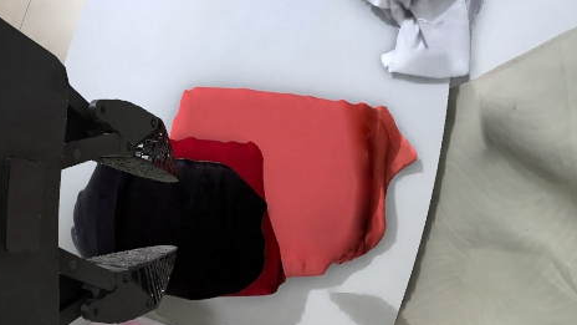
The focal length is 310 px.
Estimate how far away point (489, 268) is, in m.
0.24
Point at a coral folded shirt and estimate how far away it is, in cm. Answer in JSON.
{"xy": [336, 174], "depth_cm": 28.6}
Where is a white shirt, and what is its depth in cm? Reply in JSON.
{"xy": [437, 21], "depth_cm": 32.4}
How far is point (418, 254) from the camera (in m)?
0.34
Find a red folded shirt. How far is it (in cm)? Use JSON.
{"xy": [244, 160], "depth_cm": 27.2}
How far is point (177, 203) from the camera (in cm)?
23.3
